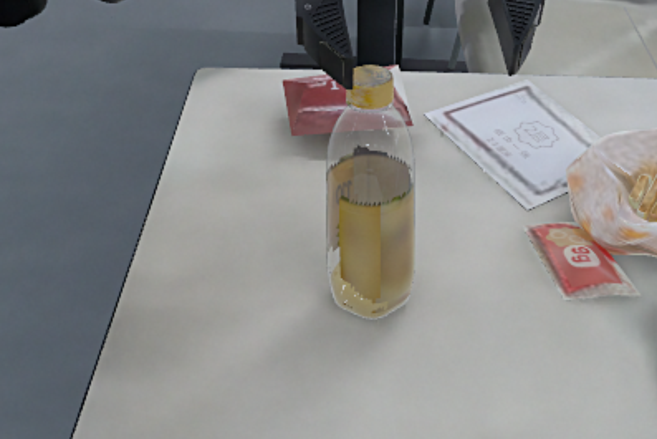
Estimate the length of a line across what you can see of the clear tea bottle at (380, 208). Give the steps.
True size ≈ 6.1 cm
Edge pixels: (326, 208), (414, 208)
Apparent size = 414 − 326 = 88 px
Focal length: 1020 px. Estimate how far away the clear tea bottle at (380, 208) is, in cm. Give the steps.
Distance from the camera = focal length × true size / apparent size = 1020 × 6.1 / 88 = 70.7 cm
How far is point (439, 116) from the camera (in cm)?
97.4
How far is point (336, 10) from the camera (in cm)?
62.3
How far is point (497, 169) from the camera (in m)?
0.899
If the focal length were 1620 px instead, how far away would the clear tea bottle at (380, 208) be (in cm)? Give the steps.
Distance from the camera = focal length × true size / apparent size = 1620 × 6.1 / 88 = 112.3 cm
